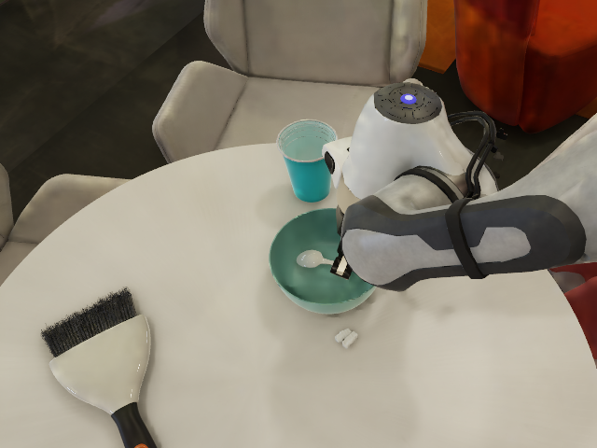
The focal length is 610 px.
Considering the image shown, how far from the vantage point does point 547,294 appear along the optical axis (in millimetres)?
888

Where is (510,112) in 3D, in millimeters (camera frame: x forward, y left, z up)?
(2026, -704, 370)

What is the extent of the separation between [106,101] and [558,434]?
2103mm

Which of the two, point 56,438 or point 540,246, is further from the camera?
point 56,438

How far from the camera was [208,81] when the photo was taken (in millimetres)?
1549

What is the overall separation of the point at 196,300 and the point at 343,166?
350 millimetres

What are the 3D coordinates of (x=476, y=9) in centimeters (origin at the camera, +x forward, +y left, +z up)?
(178.8, -52.0, 62.7)

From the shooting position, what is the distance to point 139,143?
224.4 cm

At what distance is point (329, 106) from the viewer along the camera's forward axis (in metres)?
1.597

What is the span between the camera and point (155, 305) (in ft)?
3.059

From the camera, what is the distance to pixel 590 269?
1.082 m

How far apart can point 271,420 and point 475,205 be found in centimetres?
45.6

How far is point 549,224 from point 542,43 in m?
1.499

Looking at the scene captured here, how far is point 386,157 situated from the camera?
635 millimetres

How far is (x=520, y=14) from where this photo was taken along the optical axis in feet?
5.491

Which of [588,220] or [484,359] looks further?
[484,359]

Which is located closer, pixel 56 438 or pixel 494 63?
pixel 56 438

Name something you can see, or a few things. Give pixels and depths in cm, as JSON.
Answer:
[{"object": "turquoise cup", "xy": [297, 136], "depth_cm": 100.1}, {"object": "white plastic spoon", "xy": [309, 260], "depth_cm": 92.1}, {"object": "white brush", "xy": [104, 364], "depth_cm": 84.2}]
